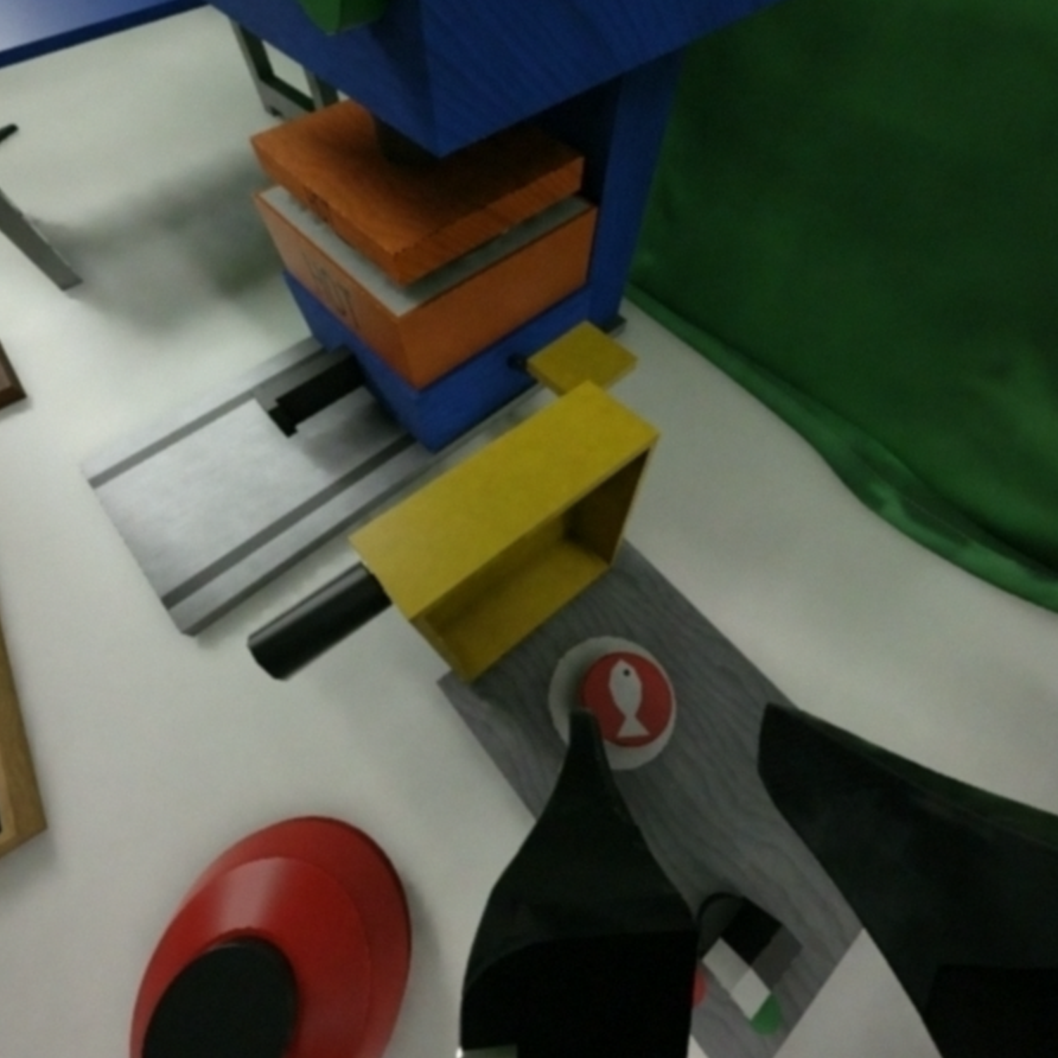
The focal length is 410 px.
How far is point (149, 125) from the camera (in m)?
0.444
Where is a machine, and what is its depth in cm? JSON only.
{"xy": [458, 89], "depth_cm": 10.8}
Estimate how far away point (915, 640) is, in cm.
23.7
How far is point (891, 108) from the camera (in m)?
0.199
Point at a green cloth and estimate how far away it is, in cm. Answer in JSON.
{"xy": [911, 498], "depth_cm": 27.0}
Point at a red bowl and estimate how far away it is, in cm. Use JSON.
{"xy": [254, 946], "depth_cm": 14.3}
